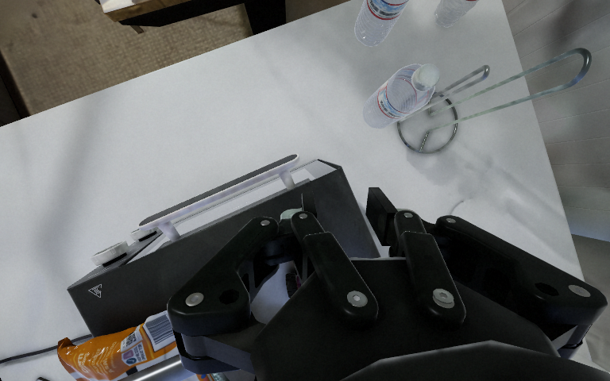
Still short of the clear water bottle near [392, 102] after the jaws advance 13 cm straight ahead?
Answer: yes
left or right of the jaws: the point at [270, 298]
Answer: left
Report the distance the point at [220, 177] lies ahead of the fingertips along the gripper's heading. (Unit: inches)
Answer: 12.5 in
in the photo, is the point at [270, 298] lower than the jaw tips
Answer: yes
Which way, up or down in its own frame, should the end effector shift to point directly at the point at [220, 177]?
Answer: down
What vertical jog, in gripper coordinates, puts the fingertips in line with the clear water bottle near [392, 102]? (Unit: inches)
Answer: up: 1.8 in
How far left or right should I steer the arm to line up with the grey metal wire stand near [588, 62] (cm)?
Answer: right: 24.2 cm
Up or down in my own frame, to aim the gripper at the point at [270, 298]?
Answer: down
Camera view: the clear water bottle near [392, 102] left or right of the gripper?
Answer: right
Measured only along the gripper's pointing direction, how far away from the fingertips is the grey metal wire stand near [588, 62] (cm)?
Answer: 9.3 cm
